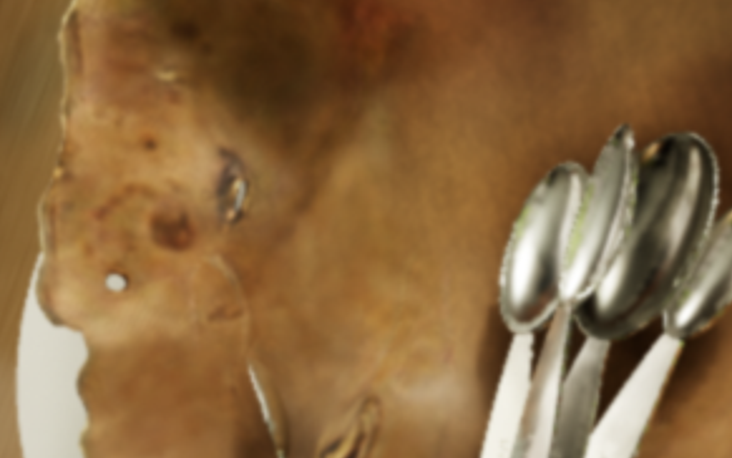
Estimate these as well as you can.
Input: Tell me the distance from the viewpoint to the metal measuring spoons at (564, 237).
[A] 13.3 inches
[B] 3.8 inches
[C] 7.1 inches
Output: C
Input: Distance, point (682, 273) to the metal measuring spoons at (564, 237)?
[A] 0.4 inches
[B] 1.5 inches
[C] 0.9 inches
[D] 0.6 inches
Output: B
Input: What is the depth value of point (56, 177)?
[A] 43.0 inches
[B] 9.7 inches
[C] 20.4 inches
[D] 90.6 inches
Output: B
Input: What distance is point (491, 122) from the camera at?
[A] 8.2 inches
[B] 5.6 inches
Output: A
